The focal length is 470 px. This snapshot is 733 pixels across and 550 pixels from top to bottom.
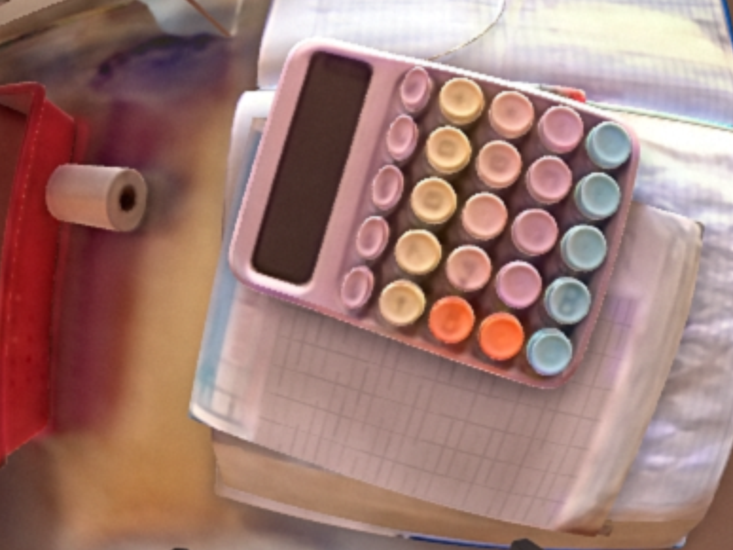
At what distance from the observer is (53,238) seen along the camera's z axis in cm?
27.3

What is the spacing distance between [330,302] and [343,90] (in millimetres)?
85

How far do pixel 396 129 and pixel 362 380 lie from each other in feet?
0.345

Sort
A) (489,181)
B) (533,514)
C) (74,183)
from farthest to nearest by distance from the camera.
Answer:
(74,183)
(533,514)
(489,181)

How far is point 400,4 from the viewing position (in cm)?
21.9

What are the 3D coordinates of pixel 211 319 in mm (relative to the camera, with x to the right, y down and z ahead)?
(-72, 21, 208)

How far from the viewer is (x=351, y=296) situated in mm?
174

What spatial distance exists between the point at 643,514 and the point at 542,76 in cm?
21.7

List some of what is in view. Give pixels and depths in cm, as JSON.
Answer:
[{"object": "pink calculator", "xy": [493, 217], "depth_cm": 16.2}, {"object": "white paper roll", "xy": [97, 190], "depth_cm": 22.9}]

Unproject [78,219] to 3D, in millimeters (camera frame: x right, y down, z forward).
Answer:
(-172, -32, 242)

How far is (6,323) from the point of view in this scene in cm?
23.0

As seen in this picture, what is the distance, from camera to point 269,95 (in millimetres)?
214

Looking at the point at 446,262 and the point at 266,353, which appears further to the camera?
the point at 266,353

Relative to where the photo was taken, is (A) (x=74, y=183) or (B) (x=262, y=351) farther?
(A) (x=74, y=183)

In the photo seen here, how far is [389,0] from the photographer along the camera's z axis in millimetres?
220

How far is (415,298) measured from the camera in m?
0.169

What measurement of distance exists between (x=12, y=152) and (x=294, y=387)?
27.3 cm

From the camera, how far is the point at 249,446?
0.224 meters
